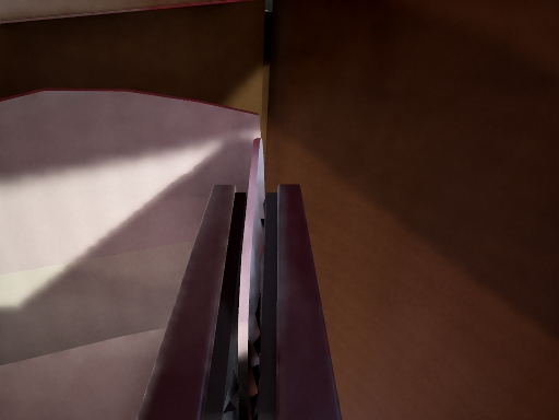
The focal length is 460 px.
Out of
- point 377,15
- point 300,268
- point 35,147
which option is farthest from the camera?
point 377,15

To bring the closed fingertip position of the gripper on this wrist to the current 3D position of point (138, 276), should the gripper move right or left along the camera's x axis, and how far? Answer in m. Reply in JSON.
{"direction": "left", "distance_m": 0.030}

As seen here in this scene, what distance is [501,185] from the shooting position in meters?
0.093

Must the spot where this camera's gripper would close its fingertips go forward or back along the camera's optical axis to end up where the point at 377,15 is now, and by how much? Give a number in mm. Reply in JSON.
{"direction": "forward", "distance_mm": 20}

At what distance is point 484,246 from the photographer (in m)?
0.101

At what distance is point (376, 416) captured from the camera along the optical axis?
0.518 feet

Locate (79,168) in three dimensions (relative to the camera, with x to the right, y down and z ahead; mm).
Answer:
(-39, -8, 91)

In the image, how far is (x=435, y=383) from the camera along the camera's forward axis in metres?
0.129

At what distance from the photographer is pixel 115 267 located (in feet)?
0.352

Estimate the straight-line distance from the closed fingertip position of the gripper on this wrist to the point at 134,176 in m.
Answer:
0.030

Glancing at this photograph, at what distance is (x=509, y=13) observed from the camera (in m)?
0.081

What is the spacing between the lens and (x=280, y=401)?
0.048 m

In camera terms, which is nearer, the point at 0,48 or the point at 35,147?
the point at 35,147

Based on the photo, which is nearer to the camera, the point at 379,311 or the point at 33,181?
the point at 33,181

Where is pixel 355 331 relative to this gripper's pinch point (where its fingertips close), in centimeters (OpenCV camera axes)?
(3.0, 3.5, 6.5)

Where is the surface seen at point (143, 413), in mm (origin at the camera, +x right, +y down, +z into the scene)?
(-14, 21, 47)

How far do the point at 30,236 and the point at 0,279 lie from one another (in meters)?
0.013

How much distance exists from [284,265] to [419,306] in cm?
7.2

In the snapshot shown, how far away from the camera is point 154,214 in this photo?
10.3 cm

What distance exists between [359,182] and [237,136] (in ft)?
0.152

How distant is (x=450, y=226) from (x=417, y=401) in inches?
2.41

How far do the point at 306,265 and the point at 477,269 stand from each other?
2.24 inches

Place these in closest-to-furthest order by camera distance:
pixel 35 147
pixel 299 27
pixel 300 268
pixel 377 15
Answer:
pixel 300 268 → pixel 35 147 → pixel 377 15 → pixel 299 27

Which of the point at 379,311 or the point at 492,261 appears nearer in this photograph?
the point at 492,261

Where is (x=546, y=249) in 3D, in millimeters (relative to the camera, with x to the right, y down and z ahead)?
(51, 8, 89)

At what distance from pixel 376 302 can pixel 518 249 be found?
0.054 m

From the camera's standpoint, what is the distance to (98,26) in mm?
126
